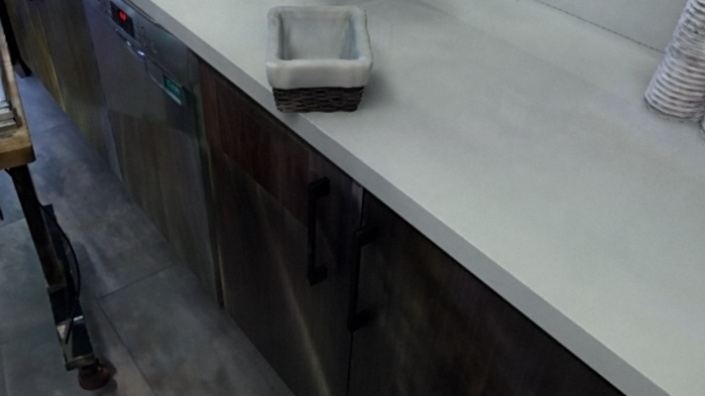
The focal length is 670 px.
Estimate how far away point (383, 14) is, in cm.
123.8
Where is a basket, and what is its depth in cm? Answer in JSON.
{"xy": [301, 72], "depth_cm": 93.4}
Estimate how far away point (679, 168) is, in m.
0.873
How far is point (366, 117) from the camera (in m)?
0.981
